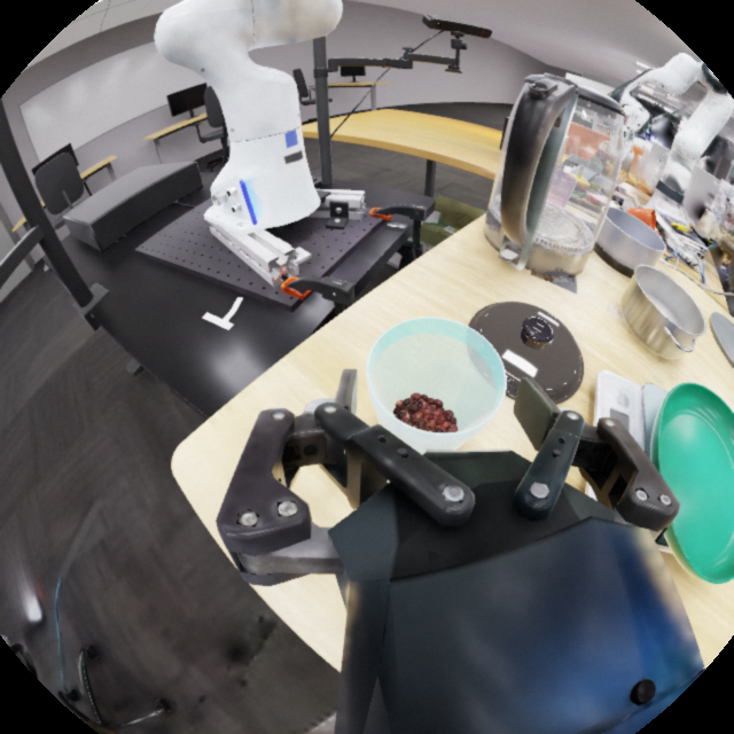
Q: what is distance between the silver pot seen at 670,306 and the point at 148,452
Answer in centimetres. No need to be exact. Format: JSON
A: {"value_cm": 155}
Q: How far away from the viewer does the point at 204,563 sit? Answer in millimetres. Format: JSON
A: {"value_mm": 789}
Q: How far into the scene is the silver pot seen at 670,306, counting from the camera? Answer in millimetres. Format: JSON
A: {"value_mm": 278}
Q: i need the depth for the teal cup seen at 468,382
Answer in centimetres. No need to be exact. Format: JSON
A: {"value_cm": 20}
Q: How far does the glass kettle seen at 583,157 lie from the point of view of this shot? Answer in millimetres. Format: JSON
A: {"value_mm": 209}
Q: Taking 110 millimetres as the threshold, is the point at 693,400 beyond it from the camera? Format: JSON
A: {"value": true}
